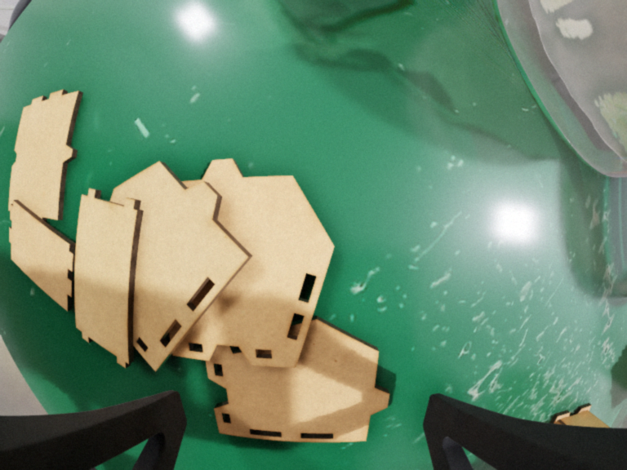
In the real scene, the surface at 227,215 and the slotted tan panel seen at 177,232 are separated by 1.5 cm, point to point.
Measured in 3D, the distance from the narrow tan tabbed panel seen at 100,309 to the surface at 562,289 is 17.6 cm.
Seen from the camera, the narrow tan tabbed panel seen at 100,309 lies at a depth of 7.4 cm.
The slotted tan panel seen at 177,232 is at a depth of 7.1 cm.
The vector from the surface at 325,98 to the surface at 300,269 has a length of 5.0 cm.
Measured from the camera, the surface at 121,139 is 7.7 cm away.
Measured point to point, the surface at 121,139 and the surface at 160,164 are 2.6 cm apart.
